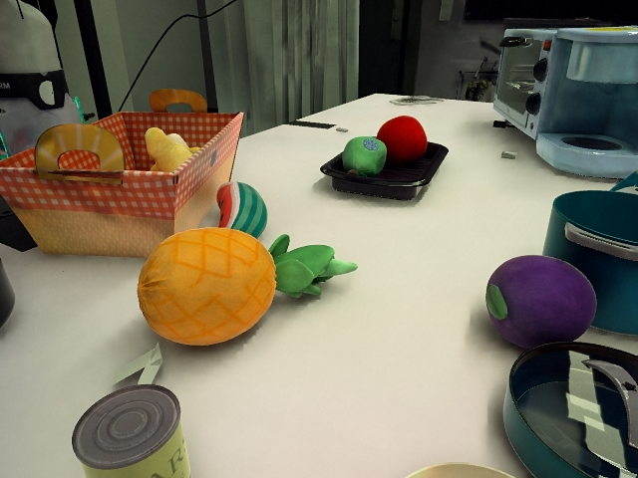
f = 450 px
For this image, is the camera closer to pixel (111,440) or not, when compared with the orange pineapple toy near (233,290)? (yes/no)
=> Yes.
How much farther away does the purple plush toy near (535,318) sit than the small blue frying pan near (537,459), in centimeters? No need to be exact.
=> 7 cm.
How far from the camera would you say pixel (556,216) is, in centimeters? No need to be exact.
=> 36 cm.
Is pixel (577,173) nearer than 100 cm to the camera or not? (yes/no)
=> Yes.
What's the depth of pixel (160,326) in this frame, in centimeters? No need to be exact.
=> 29 cm.
